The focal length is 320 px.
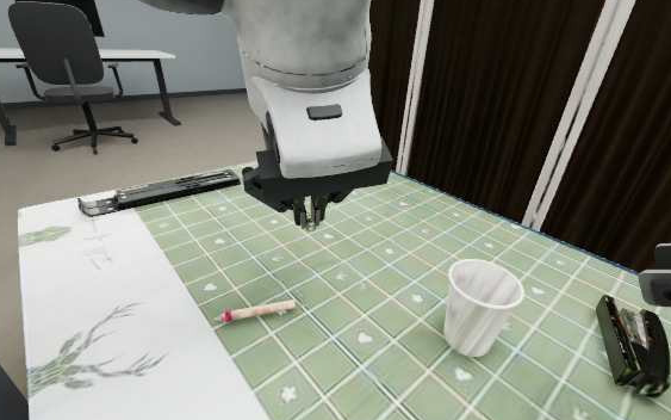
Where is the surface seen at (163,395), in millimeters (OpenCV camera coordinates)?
(-158, 171, 301)

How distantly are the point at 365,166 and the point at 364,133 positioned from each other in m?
0.02

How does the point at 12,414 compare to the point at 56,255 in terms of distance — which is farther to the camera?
the point at 56,255

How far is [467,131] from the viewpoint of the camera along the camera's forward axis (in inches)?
39.84

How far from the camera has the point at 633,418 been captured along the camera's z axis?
285mm

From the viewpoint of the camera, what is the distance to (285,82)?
0.645ft

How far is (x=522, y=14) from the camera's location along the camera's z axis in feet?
2.64

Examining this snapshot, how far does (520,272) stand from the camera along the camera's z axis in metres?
0.47

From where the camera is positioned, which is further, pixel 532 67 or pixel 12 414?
pixel 532 67

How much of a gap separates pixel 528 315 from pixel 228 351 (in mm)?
362

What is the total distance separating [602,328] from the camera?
0.37m

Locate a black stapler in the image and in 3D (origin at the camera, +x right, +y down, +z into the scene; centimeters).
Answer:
(623, 343), at (30.5, 14.1, 32.2)

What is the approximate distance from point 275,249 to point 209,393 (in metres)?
0.23

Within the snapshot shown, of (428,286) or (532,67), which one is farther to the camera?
(532,67)

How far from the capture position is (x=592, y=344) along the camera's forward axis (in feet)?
1.17

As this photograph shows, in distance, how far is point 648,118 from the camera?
699 mm

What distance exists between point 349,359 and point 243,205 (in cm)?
38.5

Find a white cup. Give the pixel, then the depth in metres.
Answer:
(473, 328), 0.315 metres

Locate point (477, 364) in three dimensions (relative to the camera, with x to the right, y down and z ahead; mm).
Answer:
(151, 165, 332)

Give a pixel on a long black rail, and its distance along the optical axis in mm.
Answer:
[122, 195], 614 mm
